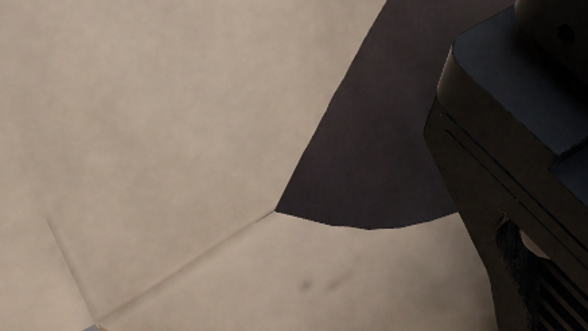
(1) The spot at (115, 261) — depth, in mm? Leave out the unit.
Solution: 116
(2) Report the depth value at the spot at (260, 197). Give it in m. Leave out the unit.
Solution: 0.131
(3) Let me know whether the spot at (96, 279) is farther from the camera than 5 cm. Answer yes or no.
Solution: Yes.
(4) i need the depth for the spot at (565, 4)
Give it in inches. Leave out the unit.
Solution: 3.5
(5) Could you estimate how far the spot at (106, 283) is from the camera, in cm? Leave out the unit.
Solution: 11.6
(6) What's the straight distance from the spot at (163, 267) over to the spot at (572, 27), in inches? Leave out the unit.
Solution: 2.7
